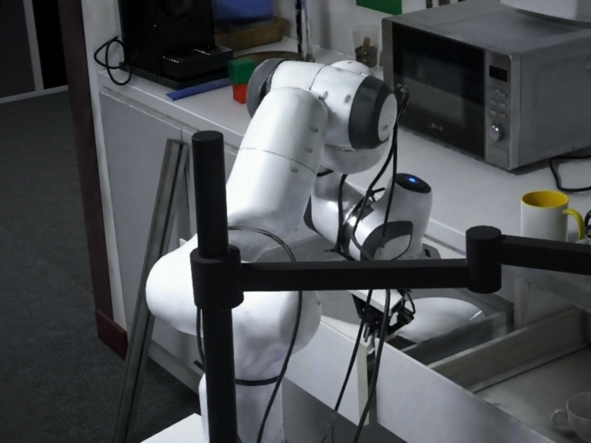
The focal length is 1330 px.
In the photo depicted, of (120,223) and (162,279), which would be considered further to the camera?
(120,223)

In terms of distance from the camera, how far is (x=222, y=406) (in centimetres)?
129.6

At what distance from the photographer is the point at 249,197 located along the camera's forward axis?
1719mm

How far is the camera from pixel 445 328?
2501mm

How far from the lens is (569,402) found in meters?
2.140

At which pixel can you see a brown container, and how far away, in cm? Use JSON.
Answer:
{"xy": [265, 34], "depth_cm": 376.8}

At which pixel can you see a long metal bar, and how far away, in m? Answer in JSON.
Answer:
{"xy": [165, 188], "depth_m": 3.274}

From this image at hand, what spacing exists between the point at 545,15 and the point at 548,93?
0.897 feet

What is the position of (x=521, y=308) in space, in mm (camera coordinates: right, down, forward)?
(405, 155, 2377)

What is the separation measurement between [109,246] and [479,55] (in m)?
1.566

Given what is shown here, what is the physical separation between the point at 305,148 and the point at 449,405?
0.550m

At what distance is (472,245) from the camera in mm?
1210

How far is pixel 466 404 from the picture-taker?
6.642 ft

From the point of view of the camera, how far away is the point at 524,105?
8.660 ft

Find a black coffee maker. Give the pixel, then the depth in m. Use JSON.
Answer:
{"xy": [165, 32], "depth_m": 3.410}

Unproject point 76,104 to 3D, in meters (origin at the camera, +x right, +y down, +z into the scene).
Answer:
(-0.627, -0.334, 3.802)

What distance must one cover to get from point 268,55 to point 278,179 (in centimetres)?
202.9

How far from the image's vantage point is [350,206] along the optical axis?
2193mm

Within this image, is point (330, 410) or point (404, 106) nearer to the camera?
point (404, 106)

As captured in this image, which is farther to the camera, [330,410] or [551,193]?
[330,410]
